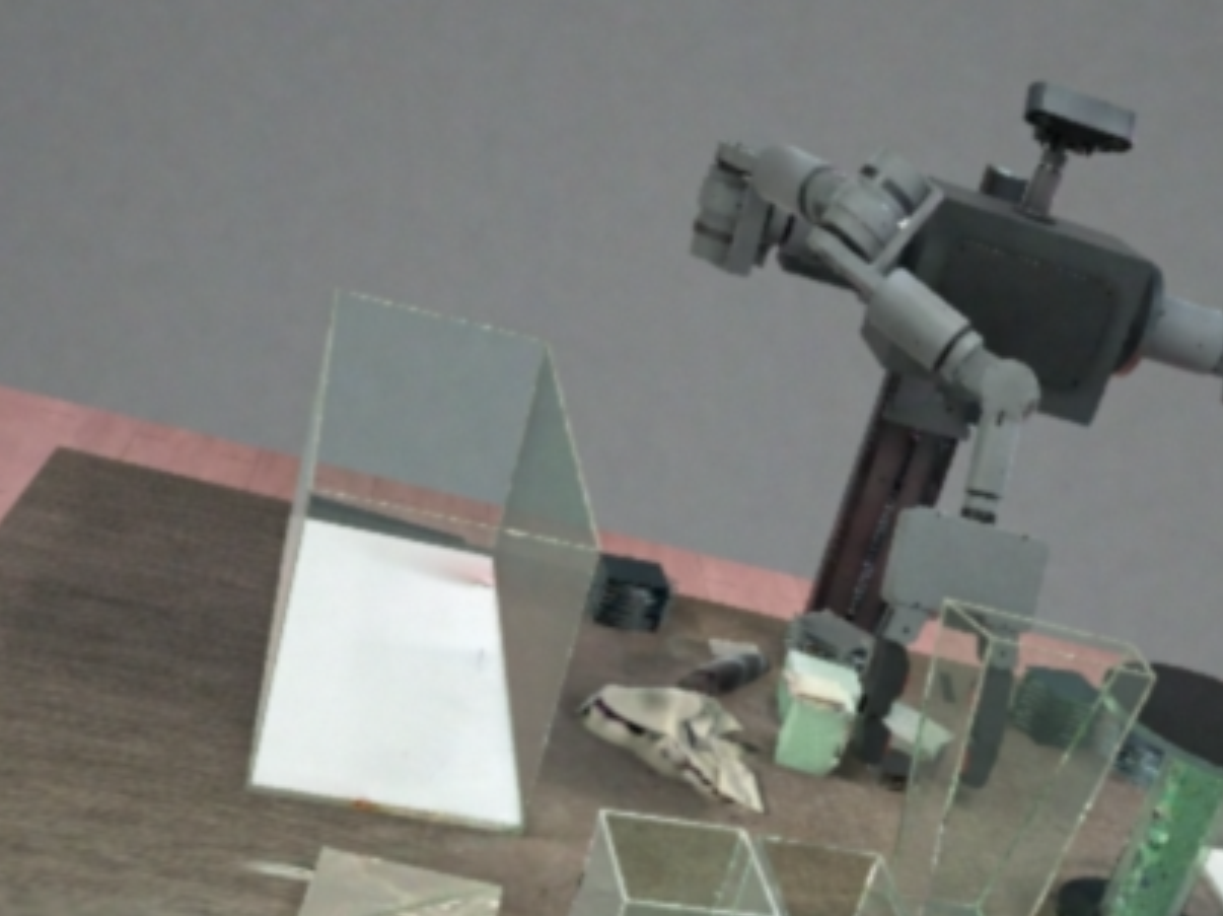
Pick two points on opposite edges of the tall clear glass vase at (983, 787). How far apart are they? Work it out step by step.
Physical span ~ 17.8 cm
Endpoints: (909, 769), (1086, 813)
Span in pixels = sqrt((1086 - 909)**2 + (813 - 769)**2) = 182 px
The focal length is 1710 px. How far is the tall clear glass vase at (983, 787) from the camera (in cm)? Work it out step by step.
Distance from the camera = focal length * physical span / span in pixels = 1710 * 17.8 / 182 = 167.2 cm
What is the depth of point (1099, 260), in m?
2.319
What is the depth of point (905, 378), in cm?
255.9
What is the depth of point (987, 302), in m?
2.316
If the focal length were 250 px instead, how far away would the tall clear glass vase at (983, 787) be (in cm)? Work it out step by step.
Distance from the camera = focal length * physical span / span in pixels = 250 * 17.8 / 182 = 24.5 cm
